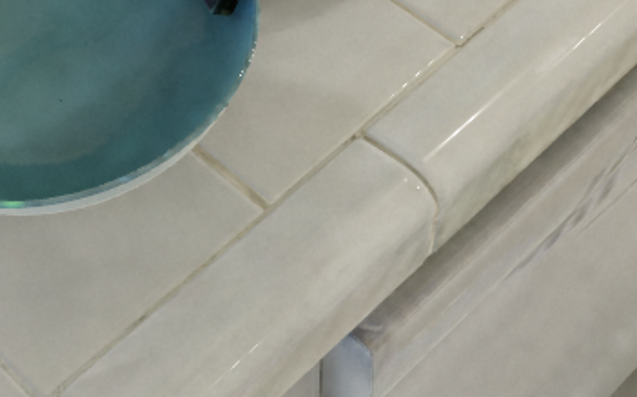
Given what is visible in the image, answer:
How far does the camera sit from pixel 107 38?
449mm

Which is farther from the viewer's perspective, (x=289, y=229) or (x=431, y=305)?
(x=431, y=305)

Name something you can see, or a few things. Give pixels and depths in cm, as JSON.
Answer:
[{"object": "blue bowl", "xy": [84, 22], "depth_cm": 45.2}]

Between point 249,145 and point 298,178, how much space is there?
0.025 meters

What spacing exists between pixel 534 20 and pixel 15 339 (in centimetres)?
24.8

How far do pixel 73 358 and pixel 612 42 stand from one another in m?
0.259

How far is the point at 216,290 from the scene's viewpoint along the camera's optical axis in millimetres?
447

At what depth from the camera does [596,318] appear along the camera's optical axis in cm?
96.0

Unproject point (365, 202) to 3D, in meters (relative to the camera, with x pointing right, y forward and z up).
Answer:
(0.018, 0.467, -0.001)

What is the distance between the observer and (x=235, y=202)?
47.0 centimetres

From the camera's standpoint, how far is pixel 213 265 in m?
0.455

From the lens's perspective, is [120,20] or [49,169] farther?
[120,20]

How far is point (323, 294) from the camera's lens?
0.452 m

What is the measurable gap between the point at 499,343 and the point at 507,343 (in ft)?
0.056

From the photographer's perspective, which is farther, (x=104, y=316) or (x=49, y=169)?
(x=104, y=316)

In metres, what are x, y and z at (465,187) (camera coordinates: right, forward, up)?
(0.058, 0.490, 0.004)

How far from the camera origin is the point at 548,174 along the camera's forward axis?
1.856ft

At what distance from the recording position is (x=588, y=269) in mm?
823
